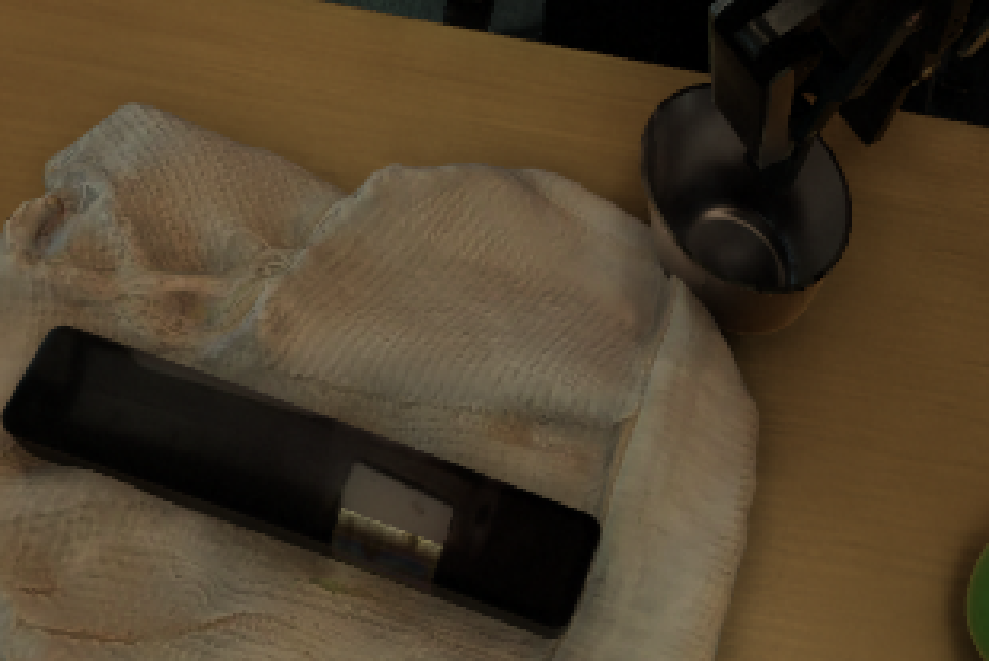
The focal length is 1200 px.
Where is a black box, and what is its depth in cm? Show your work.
Position in the image: (534, 585)
Opposite edges: (22, 380), (586, 580)
Size in pixels = √((586 - 22)² + (580 - 380)²) = 598 px
Actual size ≈ 20.7 cm
Distance = focal length · actual size / size in pixels = 1200 · 20.7 / 598 = 41.5 cm
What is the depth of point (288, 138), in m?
0.507
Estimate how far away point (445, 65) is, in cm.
52.4
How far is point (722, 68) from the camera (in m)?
0.384
